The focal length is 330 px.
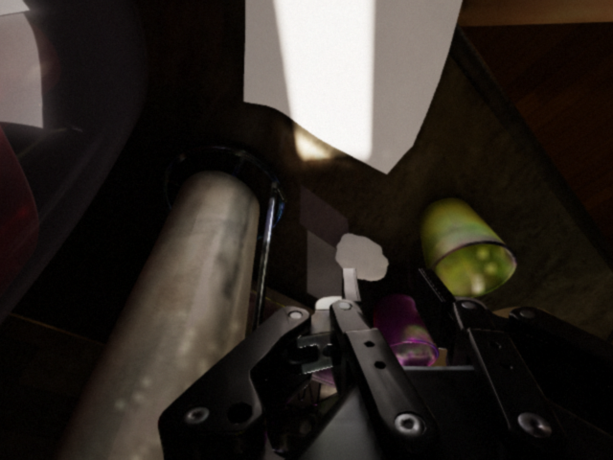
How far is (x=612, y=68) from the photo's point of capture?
108.9 centimetres

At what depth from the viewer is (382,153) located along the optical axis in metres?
0.318

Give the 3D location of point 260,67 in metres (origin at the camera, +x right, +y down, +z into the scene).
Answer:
(-0.037, -0.132, 0.270)

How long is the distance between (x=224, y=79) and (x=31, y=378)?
484 mm

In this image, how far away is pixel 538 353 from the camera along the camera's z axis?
0.381ft

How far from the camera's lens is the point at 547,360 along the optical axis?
0.113m

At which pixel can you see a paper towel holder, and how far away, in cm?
(245,155), 31.5 cm

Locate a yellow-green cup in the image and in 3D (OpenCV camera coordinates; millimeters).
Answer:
(464, 257), at (177, 31, 359)

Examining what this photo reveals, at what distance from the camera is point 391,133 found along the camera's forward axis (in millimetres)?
304

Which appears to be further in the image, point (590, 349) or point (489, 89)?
point (489, 89)

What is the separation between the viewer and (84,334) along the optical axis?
0.531 metres

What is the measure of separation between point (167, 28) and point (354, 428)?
0.972ft

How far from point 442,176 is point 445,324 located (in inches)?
9.64

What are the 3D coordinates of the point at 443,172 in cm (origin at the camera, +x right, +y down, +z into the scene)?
(14.3, -6.0, 33.3)

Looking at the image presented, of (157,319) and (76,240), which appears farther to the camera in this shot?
(76,240)

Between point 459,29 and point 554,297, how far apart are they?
16.21 inches

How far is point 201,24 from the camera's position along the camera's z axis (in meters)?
0.255

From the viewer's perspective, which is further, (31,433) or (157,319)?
(31,433)

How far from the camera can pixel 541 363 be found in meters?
0.115
